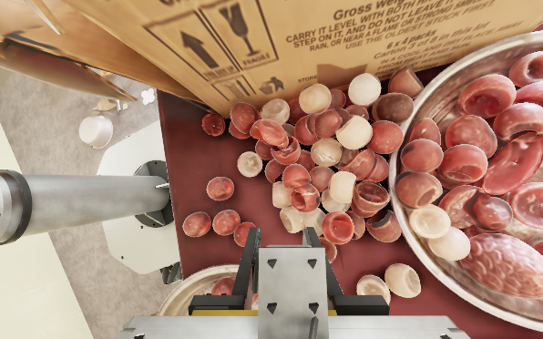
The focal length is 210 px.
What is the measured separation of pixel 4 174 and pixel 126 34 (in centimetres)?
50.3

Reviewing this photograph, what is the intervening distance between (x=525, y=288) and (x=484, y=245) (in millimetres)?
35

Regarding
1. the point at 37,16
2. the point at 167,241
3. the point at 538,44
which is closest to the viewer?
the point at 37,16

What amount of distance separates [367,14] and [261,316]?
0.604ft

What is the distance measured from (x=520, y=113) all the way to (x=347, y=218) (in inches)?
6.64

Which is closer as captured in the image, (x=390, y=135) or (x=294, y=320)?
(x=294, y=320)

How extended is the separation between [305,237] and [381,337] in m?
0.089

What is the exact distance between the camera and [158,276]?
1.137 metres

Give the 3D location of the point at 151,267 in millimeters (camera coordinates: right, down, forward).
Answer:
(-444, 362, 770)

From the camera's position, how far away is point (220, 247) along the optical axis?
27.7 centimetres

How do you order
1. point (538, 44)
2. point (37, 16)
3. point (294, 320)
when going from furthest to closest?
point (538, 44)
point (37, 16)
point (294, 320)

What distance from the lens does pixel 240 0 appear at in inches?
4.51

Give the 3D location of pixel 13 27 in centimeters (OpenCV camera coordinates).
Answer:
(-16.8, -9.2, 13.5)

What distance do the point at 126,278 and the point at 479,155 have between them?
1563 millimetres

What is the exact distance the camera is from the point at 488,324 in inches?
7.98

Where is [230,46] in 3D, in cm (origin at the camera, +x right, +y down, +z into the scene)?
(-3.0, -8.9, 14.8)

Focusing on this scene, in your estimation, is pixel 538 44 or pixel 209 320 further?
pixel 538 44

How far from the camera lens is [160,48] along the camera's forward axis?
0.142 meters

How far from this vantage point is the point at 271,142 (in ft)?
0.668

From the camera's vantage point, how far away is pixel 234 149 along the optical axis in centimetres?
27.8

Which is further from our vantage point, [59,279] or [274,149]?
[59,279]

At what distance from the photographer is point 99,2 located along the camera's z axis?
0.102 metres

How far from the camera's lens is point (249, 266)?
0.134 meters
